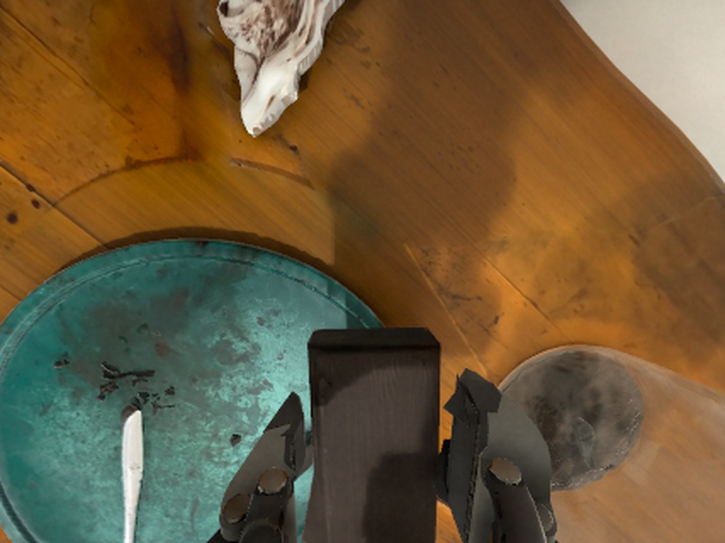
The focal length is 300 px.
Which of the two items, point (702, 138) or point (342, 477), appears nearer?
point (342, 477)

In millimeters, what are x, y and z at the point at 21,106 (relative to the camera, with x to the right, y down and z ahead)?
(-199, -97, 176)

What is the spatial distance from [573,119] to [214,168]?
0.23 m

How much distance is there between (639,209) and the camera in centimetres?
19.8

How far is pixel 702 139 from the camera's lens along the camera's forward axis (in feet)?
0.73

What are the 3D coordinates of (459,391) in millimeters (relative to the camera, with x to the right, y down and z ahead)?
(36, 44, 109)

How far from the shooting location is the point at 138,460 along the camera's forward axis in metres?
0.21

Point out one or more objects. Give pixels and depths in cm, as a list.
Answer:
- dark brown block (374,411): 13.0 cm

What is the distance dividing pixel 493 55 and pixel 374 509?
256 millimetres

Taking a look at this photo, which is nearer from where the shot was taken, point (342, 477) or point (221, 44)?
point (342, 477)

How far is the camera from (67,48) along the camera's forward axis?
0.17m

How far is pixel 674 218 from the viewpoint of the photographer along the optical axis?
0.657 feet

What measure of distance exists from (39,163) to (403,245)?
0.23 meters

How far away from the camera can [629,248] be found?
0.666 ft

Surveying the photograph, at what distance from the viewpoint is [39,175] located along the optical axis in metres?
0.18

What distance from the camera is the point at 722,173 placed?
232 millimetres

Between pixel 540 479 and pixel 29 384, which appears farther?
pixel 29 384

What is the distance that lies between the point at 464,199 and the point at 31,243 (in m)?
0.28
